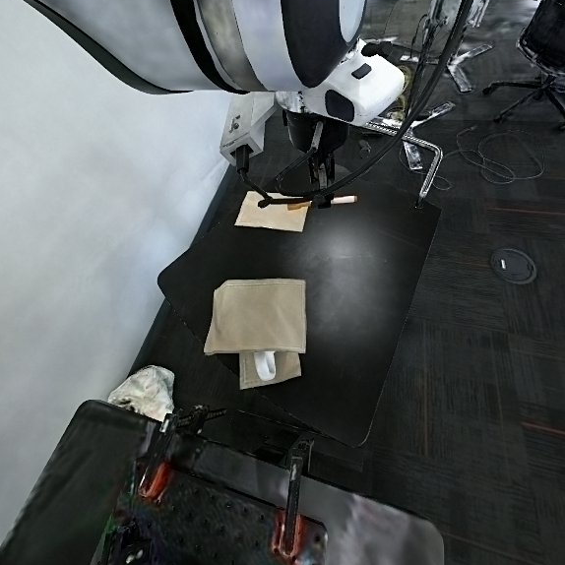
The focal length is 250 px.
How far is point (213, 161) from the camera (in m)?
1.815
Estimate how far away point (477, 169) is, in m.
1.845
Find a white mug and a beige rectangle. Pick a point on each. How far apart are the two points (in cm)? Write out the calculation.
White mug: pixel (269, 373), depth: about 34.8 cm
Beige rectangle: pixel (270, 317), depth: about 35.8 cm
Gap in the image plane: about 7.5 cm
Depth gap = 35.8 - 34.8 = 1.0 cm
Straight-line distance = sqrt(gap in the image plane^2 + depth gap^2) = sqrt(7.5^2 + 1.0^2) = 7.6 cm
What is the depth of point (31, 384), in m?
0.895
